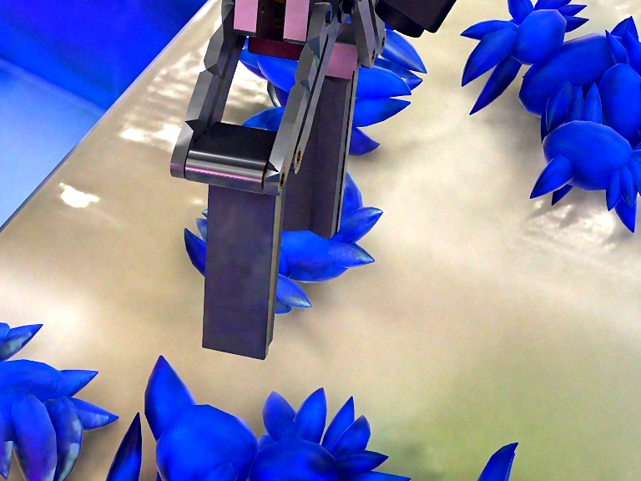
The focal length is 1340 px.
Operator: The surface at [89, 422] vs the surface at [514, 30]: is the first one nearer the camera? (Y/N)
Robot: Y
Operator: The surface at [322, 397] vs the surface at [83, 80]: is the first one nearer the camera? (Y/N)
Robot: Y
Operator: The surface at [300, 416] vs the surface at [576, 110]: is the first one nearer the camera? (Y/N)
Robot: Y
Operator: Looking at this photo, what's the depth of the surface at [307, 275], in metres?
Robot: 0.581 meters
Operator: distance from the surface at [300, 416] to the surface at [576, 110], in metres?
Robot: 0.214 meters
